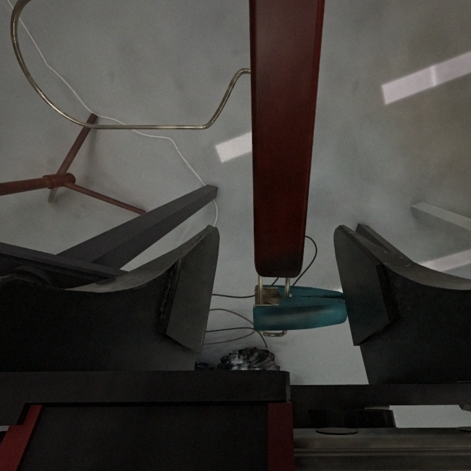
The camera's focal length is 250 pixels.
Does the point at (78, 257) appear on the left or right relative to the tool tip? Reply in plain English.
For alignment with the point at (78, 257), the direction of travel is left.
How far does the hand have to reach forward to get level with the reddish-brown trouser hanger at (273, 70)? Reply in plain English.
For the fingertips to be even with the reddish-brown trouser hanger at (273, 70), the arm must advance 2.7 cm.
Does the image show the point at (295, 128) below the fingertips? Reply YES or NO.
NO.
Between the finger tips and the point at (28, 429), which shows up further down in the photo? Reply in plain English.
In the photo, the point at (28, 429) appears further down.
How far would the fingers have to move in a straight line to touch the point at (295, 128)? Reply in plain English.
Straight-line range from the fingertips to the point at (295, 128): 5.4 cm.
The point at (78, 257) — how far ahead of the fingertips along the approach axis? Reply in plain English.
The point at (78, 257) lies ahead of the gripper tips, along the gripper axis, by 6.1 cm.
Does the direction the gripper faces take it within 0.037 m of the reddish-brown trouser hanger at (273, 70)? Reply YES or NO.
NO
